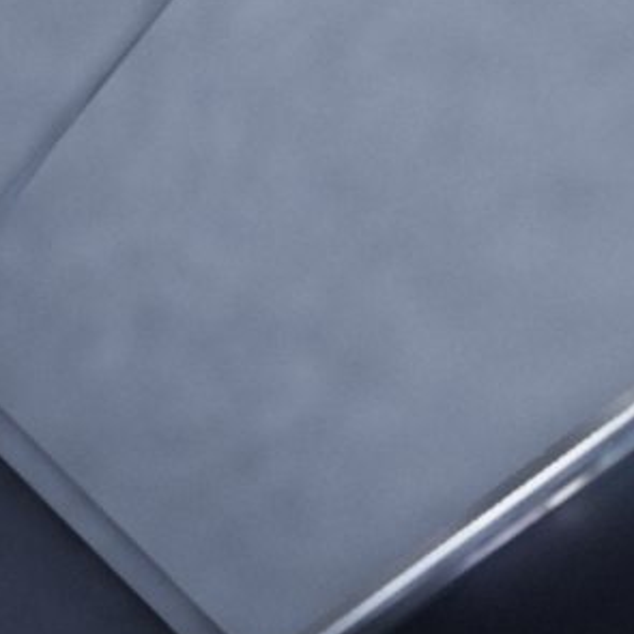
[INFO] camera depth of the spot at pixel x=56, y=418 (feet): 7.3
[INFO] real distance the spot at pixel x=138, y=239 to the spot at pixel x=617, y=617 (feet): 4.1
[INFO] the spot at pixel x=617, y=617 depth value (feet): 6.8
